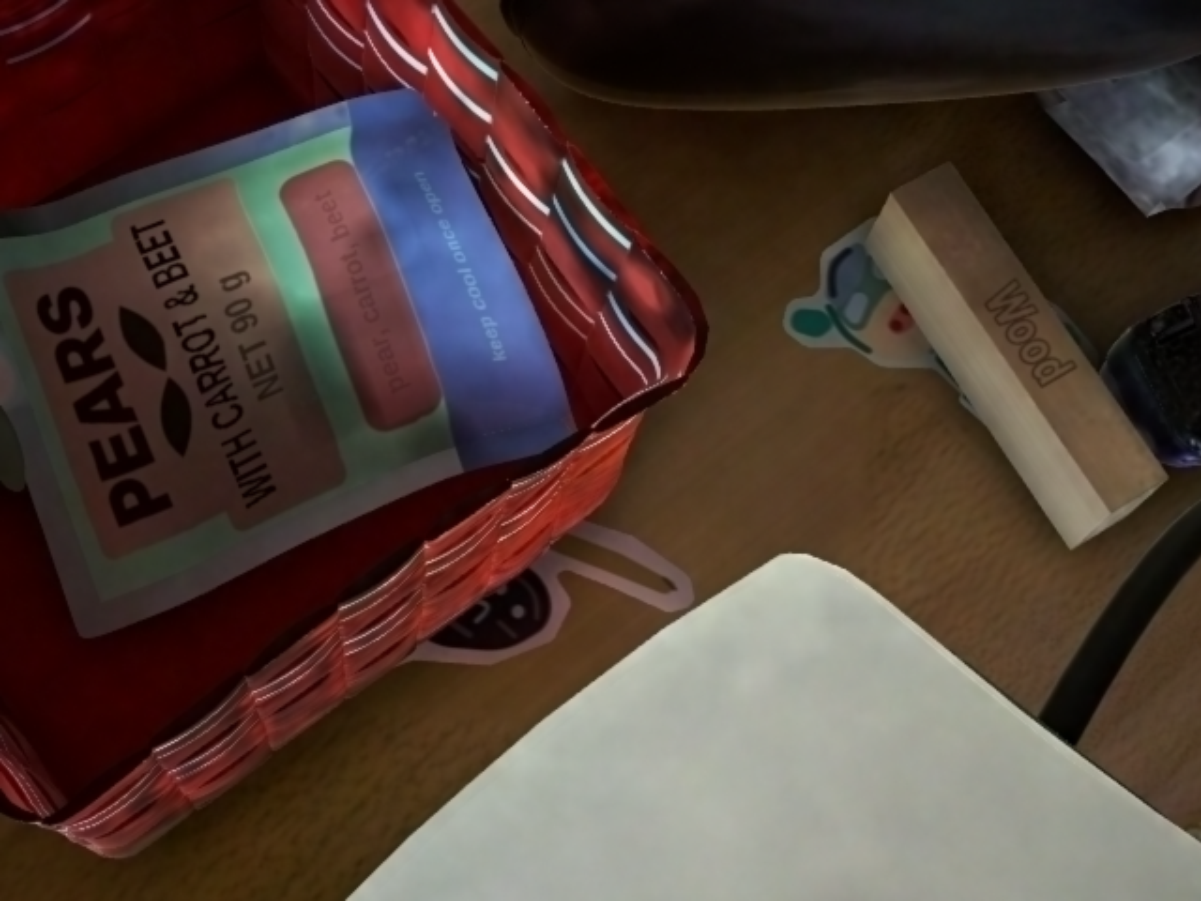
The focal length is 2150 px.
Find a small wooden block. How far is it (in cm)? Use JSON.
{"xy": [1044, 381], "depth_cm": 41.2}
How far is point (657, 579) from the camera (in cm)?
41.5
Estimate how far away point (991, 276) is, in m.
0.42
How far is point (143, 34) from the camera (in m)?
0.40
